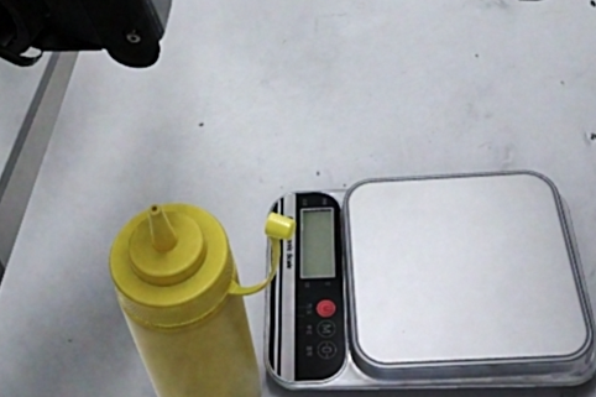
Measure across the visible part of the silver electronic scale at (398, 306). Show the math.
True span ≈ 14.3 cm
Edge pixels: (429, 175), (432, 388)
Span in pixels = √((432 - 429)² + (388 - 175)²) = 213 px
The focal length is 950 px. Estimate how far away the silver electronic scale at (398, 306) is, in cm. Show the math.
Distance from the camera = focal length × true span / span in pixels = 950 × 14.3 / 213 = 63.8 cm
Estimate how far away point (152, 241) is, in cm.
46.6
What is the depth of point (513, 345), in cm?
55.8
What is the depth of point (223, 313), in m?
0.481
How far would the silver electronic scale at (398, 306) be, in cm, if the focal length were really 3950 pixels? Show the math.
Distance from the camera = focal length × true span / span in pixels = 3950 × 14.3 / 213 = 265.2 cm
